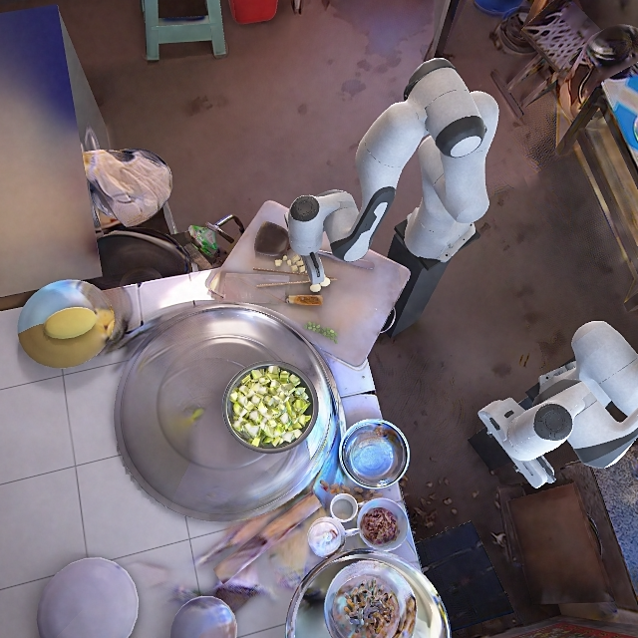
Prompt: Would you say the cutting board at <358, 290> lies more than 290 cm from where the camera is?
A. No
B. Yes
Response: A. No

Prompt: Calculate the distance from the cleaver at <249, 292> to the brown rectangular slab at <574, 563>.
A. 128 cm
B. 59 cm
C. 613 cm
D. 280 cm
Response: A. 128 cm

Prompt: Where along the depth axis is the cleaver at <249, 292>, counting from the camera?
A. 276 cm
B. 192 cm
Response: B. 192 cm

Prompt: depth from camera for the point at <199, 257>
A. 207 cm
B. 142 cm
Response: A. 207 cm

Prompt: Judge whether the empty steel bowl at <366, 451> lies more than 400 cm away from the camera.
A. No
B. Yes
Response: A. No

